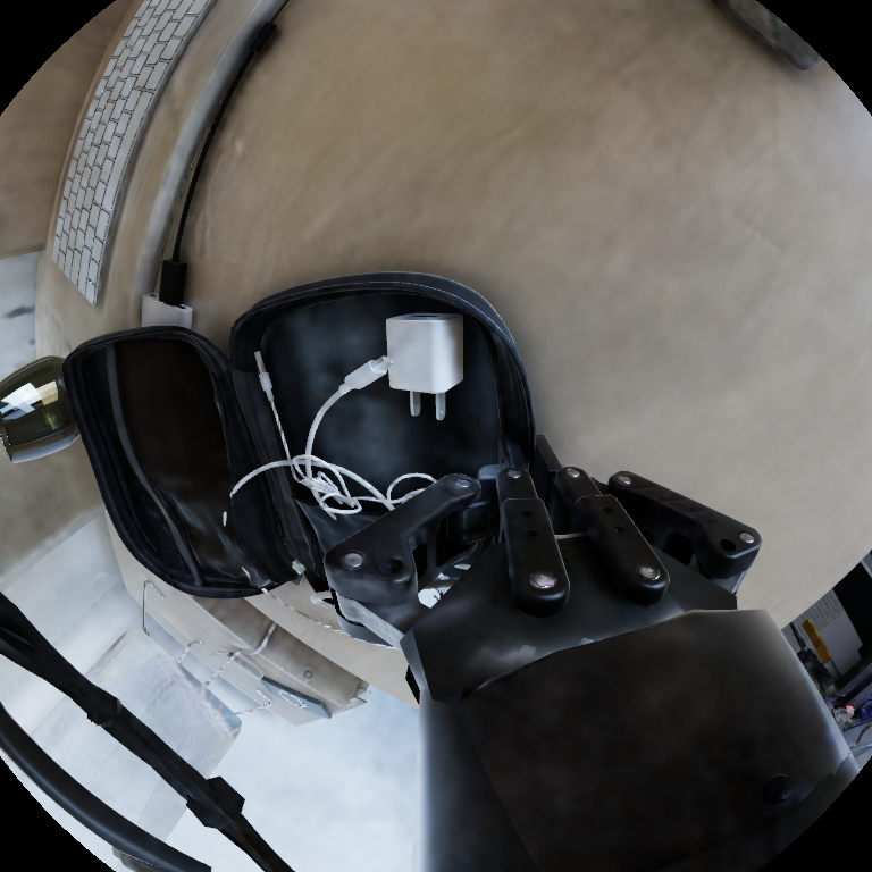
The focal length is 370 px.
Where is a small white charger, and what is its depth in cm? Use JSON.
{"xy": [416, 353], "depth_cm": 14.3}
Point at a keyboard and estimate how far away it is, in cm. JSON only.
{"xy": [81, 260], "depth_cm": 18.5}
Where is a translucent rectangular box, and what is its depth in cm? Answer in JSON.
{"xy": [142, 687], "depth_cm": 33.6}
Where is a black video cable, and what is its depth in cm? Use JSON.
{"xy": [173, 278], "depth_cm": 18.5}
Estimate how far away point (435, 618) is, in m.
0.073
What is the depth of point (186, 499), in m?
0.217
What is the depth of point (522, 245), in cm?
14.3
